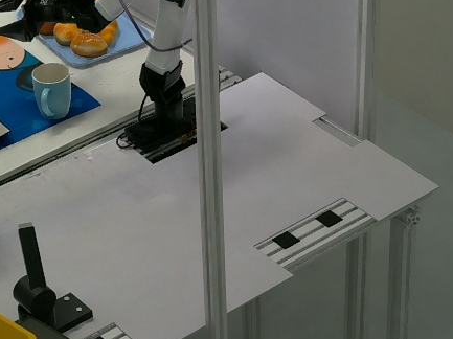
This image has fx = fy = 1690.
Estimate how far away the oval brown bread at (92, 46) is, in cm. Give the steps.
True size: about 8.5 cm
Edges: (70, 46), (106, 46)
Apparent size = 106 - 70 = 36 px
Distance from the camera = focal length * true size / apparent size = 1690 * 8.5 / 36 = 399.0 cm
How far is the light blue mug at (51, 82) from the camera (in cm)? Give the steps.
True size: about 12.4 cm
Edges: (51, 63), (51, 119)
Apparent size = 119 - 63 = 56 px
Distance from the camera = focal length * true size / apparent size = 1690 * 12.4 / 56 = 374.2 cm
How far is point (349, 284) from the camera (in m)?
3.876
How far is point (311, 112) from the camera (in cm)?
369.3
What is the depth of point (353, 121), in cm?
362.9
